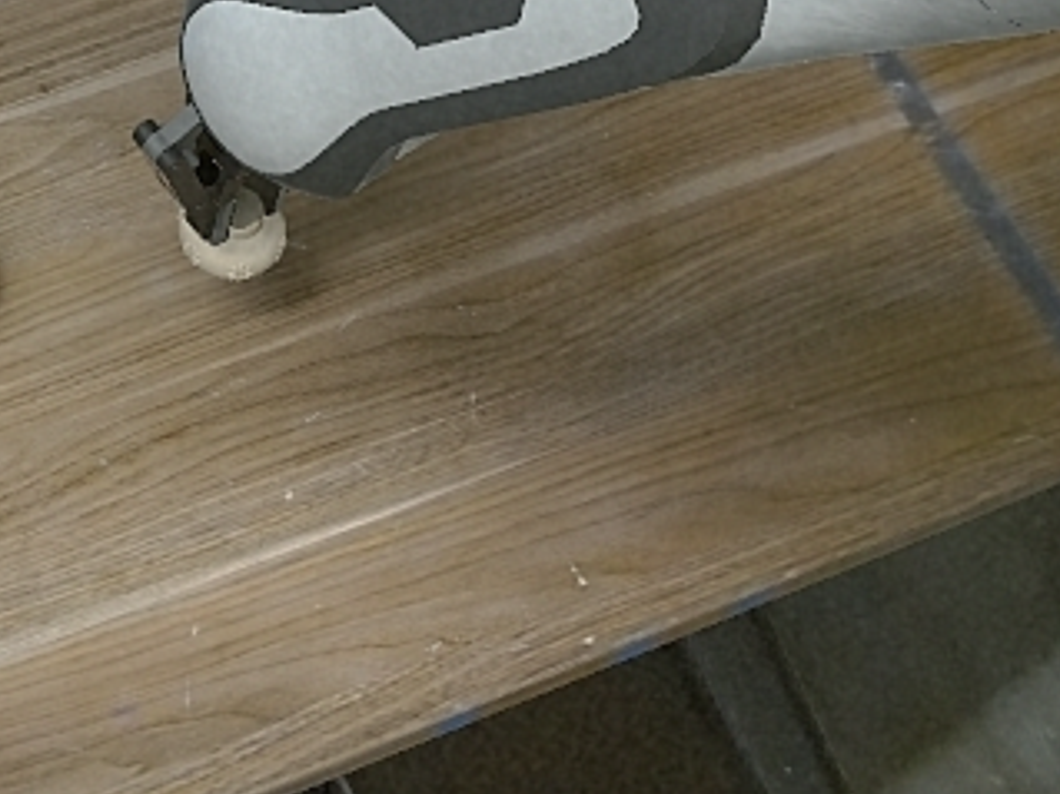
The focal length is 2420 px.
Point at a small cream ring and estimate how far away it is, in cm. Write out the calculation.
Pixel: (254, 240)
Edge pixels: (185, 255), (281, 218)
Span in the image = sqrt((281 - 185)^2 + (255 - 218)^2) = 103 px
Actual span: about 5.0 cm
Distance = focal length * actual span / span in the image = 2420 * 5.0 / 103 = 117.5 cm
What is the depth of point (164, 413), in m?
1.21
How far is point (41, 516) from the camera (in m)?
1.18
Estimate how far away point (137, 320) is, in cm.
122.8
